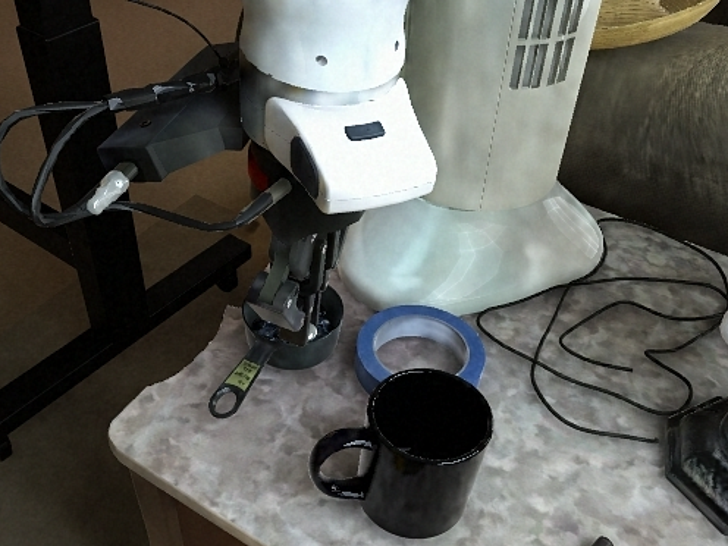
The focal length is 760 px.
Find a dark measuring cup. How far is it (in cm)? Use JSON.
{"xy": [310, 358], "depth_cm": 62.8}
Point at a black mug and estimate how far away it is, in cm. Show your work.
Pixel: (411, 423)
Edges: (367, 515), (451, 374)
Span in pixels = √((451 − 367)² + (515 − 374)²) = 164 px
Real span ≈ 11.7 cm
Depth = focal length × real span ÷ span in pixels = 760 × 11.7 ÷ 164 = 54.2 cm
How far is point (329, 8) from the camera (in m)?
0.346
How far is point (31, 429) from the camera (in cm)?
127.3
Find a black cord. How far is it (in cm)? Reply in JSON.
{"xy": [653, 411], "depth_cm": 61.9}
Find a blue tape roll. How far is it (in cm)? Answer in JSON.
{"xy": [373, 339], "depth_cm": 63.6}
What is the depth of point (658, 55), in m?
0.771
